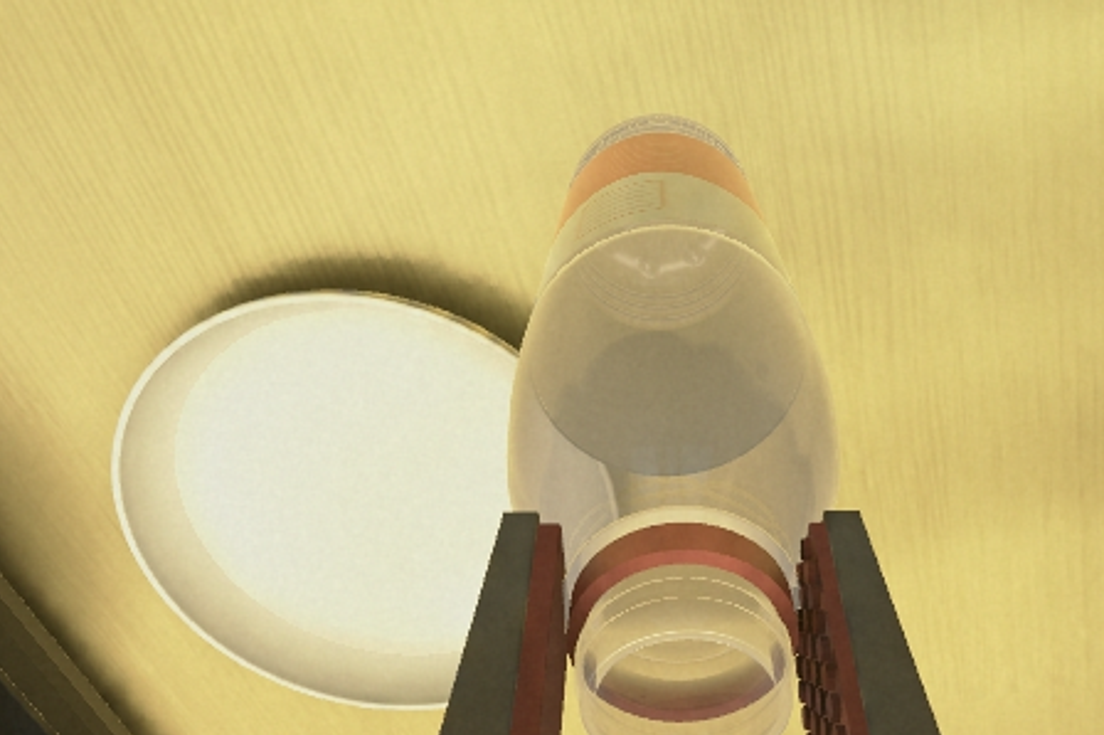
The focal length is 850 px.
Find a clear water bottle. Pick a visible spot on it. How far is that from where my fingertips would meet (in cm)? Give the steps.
Where the fingertips would meet: pixel (680, 582), depth ~ 11.9 cm
Clear water bottle: pixel (666, 484), depth ~ 11.5 cm
Forward = object depth - fingertip depth = 11.5 - 11.9 = -0.4 cm
Right of the fingertips ~ -0.2 cm
Down from the fingertips ~ -1.4 cm
Distance = sqrt(forward**2 + right**2 + down**2) = sqrt((-0.4)**2 + (-0.2)**2 + (-1.4)**2) = 1.5 cm
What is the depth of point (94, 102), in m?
0.309
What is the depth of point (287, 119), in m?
0.311
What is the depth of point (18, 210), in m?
0.328
